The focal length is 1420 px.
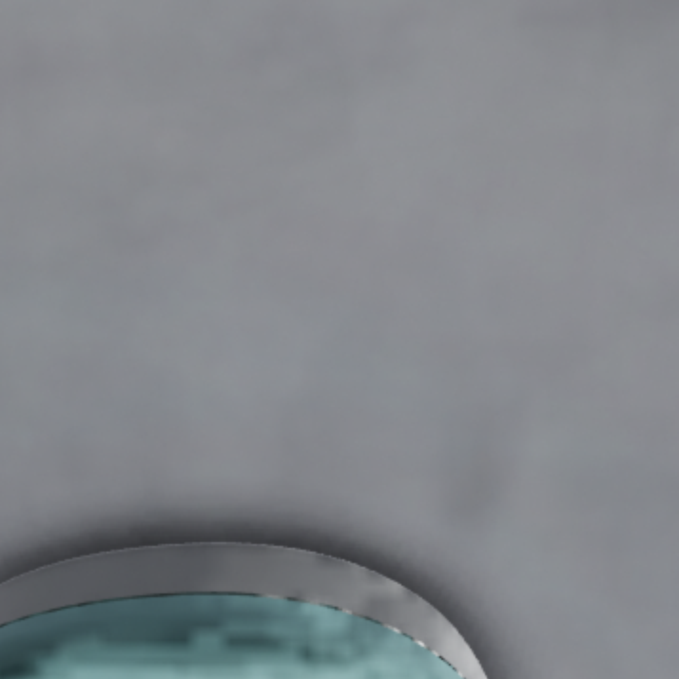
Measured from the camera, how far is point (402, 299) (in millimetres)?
140

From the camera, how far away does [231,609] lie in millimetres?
130

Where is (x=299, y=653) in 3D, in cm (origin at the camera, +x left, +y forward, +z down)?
(0.4, 12.7, 2.8)

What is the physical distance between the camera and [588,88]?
134mm

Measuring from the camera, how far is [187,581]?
0.135 m

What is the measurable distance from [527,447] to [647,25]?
0.043 m

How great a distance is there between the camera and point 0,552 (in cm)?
14.7

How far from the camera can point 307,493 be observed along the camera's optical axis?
0.146m

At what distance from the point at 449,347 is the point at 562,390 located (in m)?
0.012

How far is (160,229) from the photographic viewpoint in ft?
0.449

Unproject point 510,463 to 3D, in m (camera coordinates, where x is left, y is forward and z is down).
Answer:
(-0.018, 0.146, 0.013)

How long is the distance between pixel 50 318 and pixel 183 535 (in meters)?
0.027

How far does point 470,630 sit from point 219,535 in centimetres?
2.9

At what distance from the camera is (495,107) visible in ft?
0.439

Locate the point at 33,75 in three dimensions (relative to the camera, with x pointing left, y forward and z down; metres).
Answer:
(0.028, 0.132, -0.024)

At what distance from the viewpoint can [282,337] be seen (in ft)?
0.461

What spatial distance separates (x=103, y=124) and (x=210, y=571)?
0.044m
